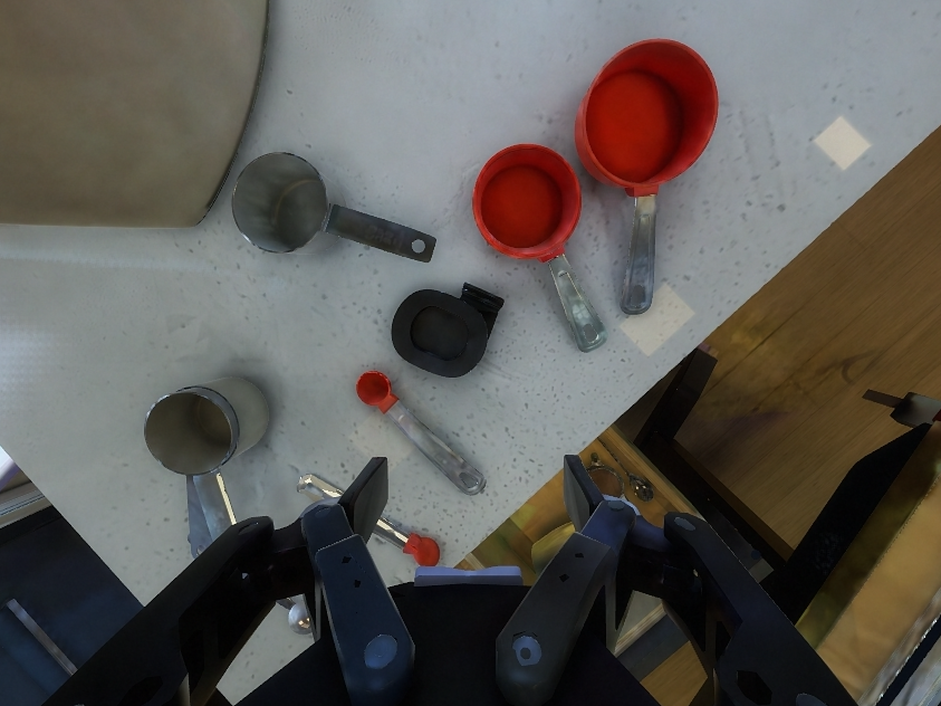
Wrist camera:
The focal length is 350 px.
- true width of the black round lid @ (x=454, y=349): 6.3 centimeters
